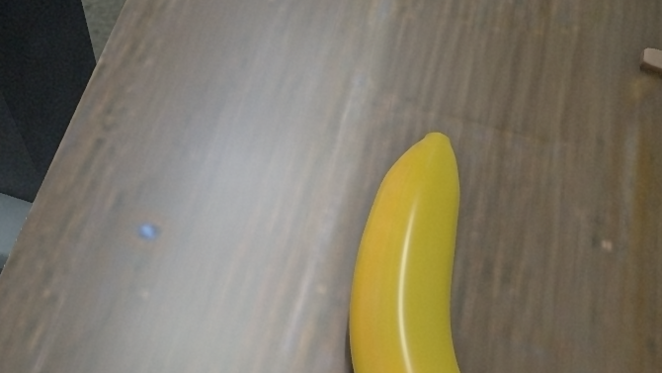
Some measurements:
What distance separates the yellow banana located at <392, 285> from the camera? 10.4 inches
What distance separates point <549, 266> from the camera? 12.4 inches
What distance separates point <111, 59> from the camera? 13.0 inches
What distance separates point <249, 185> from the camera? 12.3 inches
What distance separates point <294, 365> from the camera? 11.2 inches
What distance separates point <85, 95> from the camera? 12.6 inches
